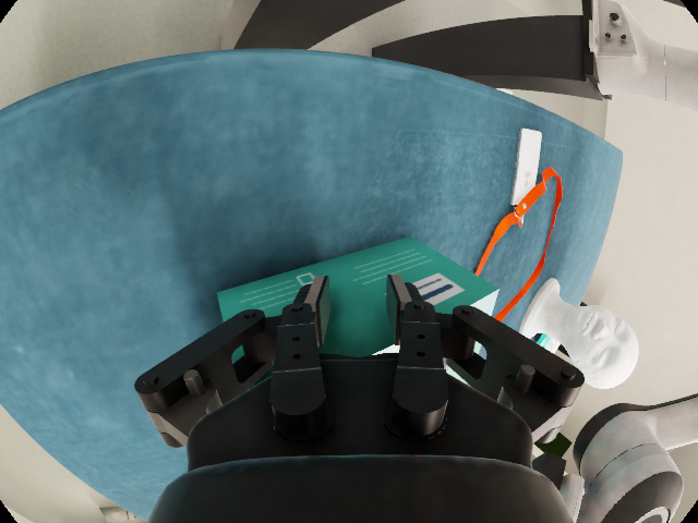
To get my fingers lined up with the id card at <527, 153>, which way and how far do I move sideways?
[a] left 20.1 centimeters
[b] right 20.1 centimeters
[b] right 20.1 centimeters
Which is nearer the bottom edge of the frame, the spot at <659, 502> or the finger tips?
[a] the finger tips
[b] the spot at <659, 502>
[b] the spot at <659, 502>
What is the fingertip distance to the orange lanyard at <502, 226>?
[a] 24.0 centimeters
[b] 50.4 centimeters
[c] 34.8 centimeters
[a] 24.0 centimeters
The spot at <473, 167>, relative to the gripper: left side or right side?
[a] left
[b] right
[b] right
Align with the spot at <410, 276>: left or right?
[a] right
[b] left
[a] right
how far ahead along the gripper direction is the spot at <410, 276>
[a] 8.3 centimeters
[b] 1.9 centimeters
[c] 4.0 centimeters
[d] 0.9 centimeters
[c] 4.0 centimeters
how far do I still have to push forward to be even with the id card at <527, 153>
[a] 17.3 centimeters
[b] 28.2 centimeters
[a] 17.3 centimeters
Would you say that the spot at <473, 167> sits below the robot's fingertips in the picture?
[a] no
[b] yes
[a] no
